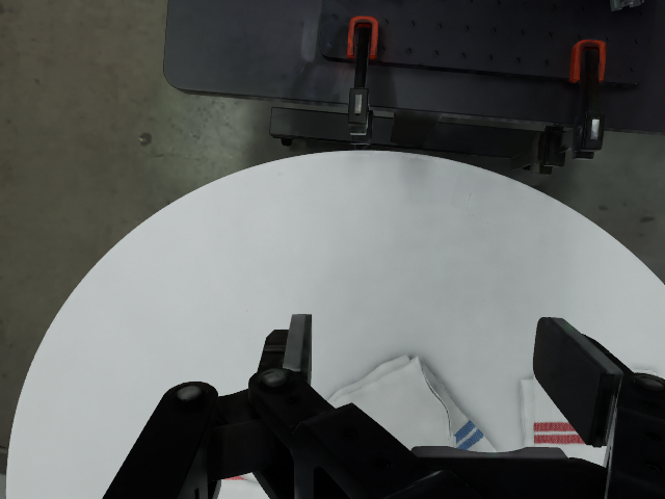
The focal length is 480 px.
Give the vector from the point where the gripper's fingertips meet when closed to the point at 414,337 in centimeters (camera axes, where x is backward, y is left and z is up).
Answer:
(-39.5, -6.6, -7.3)

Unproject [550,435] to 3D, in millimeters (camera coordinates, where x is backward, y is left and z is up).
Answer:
(-550, -248, -211)

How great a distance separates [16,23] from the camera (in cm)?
135.2

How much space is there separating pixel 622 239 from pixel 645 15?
932 millimetres

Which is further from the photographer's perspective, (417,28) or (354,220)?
(354,220)

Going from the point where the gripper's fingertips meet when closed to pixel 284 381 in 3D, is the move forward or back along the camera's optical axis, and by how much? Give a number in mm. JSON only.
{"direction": "back", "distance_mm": 57}

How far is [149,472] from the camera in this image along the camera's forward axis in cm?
8.3

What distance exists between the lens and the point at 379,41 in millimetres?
467

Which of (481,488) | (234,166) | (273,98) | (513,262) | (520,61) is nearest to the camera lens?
(481,488)

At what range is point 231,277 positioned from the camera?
22.75 inches

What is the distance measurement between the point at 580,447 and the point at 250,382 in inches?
22.27

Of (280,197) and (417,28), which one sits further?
(280,197)

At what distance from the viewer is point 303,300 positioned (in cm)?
57.2

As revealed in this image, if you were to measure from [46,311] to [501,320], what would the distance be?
1.339 metres

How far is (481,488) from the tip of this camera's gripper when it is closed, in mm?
85

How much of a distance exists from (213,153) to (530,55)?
3.318 feet

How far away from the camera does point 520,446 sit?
0.560 metres

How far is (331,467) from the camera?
0.267 ft

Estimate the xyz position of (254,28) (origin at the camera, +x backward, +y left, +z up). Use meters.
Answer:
(-0.490, 0.080, 0.224)

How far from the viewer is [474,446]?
0.554 meters

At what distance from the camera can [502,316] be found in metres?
0.551

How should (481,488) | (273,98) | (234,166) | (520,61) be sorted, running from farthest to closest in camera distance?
(234,166)
(273,98)
(520,61)
(481,488)

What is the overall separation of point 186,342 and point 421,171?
13.65 inches

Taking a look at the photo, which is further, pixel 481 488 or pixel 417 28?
pixel 417 28

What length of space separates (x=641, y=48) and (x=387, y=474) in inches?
20.12

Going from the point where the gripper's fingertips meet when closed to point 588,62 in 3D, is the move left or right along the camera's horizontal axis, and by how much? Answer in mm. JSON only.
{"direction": "right", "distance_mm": 201}

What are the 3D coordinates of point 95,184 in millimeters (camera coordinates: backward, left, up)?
(-1364, 670, 183)
